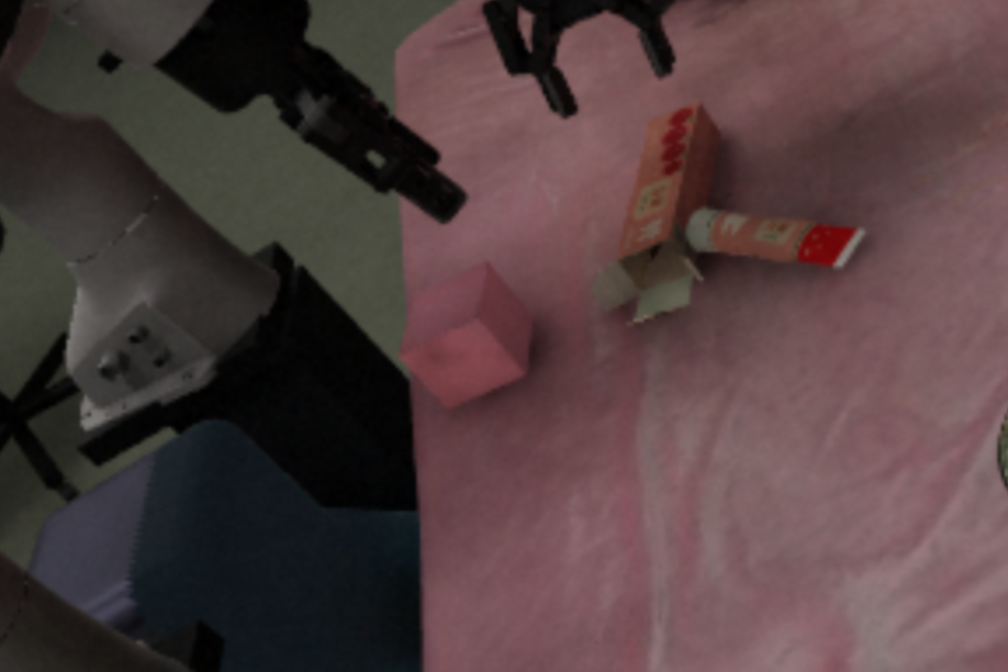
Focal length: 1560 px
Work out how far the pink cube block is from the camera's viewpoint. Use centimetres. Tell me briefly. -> Somewhere near 114cm.
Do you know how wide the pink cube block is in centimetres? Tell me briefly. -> Close to 10cm.
